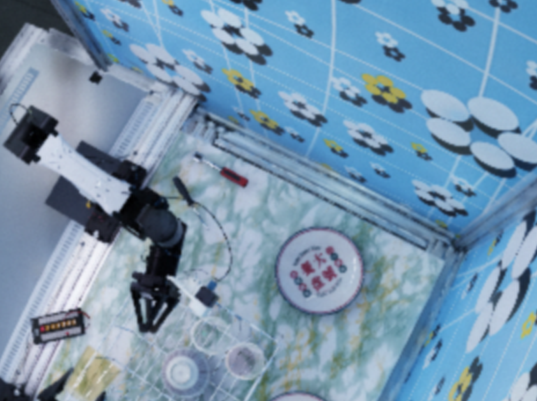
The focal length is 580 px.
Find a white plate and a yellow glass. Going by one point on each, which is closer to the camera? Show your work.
White plate: at (305, 261), depth ~ 127.6 cm
Yellow glass: at (94, 382), depth ~ 94.5 cm
Comparison: 94.5 < 127.6
Closer: yellow glass
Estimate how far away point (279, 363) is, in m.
1.251
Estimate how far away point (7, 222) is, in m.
1.291
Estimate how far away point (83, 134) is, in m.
1.334
